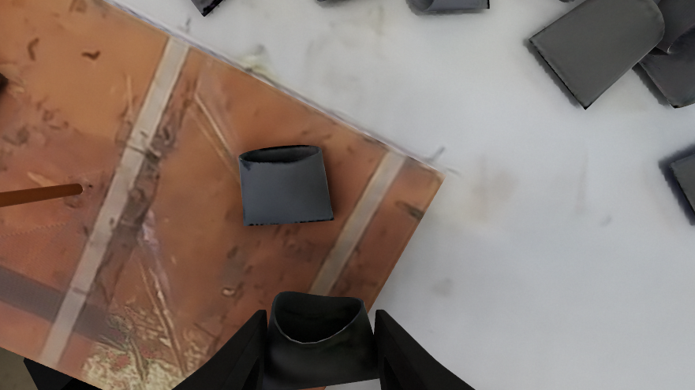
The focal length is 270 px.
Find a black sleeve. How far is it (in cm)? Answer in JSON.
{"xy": [314, 347], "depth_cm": 8.0}
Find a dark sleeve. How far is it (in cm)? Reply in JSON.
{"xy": [297, 194], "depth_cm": 11.3}
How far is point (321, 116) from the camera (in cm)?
12.5
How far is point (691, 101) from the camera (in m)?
0.127
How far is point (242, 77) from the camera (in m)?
0.123
